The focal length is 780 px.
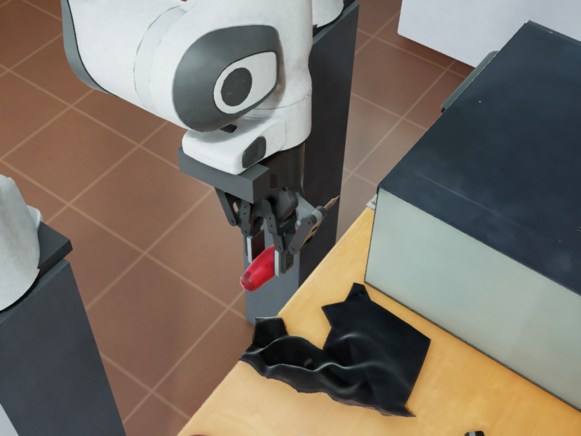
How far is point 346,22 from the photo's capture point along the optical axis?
47.07 inches

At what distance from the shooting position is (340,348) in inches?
35.20

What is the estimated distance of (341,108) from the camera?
4.395 feet

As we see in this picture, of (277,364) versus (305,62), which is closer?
(305,62)

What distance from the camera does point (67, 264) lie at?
0.869 metres

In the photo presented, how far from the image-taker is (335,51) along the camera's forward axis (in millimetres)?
1211

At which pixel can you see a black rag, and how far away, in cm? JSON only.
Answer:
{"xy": [367, 359], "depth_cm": 87.3}

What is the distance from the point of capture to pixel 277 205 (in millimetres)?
782

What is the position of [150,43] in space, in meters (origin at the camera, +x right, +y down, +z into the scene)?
(-0.109, -0.136, 0.604)

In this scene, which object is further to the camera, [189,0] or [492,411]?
[492,411]

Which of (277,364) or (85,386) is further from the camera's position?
(85,386)

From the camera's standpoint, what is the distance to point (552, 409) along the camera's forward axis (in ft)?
2.857

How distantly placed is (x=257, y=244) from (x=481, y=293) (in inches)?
9.89

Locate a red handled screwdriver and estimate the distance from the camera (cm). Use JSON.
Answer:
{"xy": [252, 273], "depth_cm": 82.9}

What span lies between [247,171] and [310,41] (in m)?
0.128

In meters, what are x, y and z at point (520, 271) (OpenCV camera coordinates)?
(0.234, 0.055, 0.789)

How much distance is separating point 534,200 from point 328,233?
0.782 m

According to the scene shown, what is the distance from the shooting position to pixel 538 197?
83.2cm

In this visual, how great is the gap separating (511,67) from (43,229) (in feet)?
1.958
